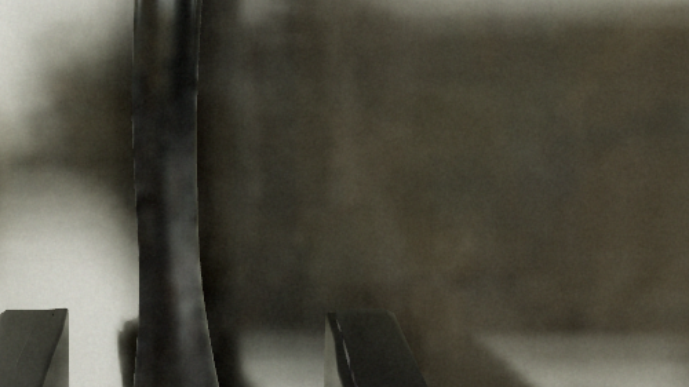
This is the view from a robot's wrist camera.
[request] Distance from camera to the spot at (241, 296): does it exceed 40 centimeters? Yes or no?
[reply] no
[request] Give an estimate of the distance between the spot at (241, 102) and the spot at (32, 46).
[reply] about 2.4 centimeters
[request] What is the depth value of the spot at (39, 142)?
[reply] about 18.2 centimeters
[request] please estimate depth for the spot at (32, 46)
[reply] about 17.7 centimeters
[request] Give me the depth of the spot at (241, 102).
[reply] about 17.8 centimeters
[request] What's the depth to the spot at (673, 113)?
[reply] about 17.3 centimeters
